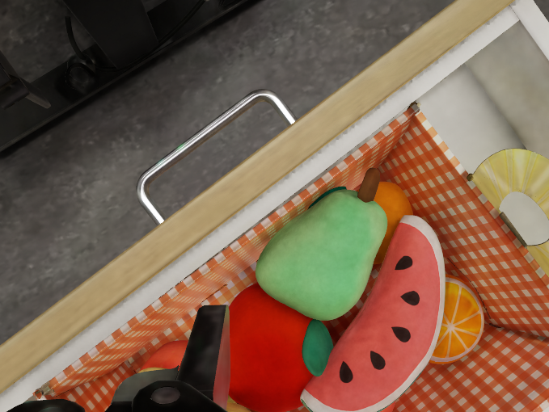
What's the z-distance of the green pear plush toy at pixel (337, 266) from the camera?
Approximately 14.2 in

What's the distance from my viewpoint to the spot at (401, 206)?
Approximately 16.3 in

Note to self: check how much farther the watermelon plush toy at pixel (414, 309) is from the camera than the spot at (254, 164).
Approximately 2.1 in

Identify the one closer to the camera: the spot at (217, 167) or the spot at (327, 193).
The spot at (327, 193)

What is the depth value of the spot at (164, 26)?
Approximately 42.1 in

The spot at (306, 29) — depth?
Approximately 46.3 in

